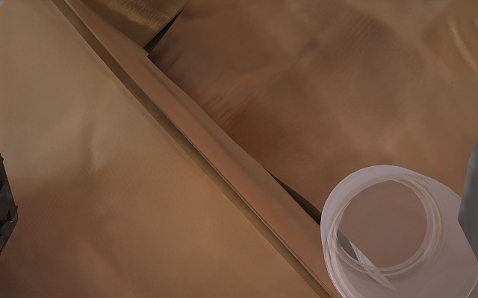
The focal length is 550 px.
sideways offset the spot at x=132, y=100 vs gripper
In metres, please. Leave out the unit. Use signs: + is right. -0.040
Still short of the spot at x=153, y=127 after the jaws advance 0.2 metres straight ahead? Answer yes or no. No.
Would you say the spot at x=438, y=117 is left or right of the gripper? right
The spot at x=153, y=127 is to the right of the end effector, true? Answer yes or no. No.
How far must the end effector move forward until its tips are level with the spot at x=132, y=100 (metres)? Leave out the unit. 0.104
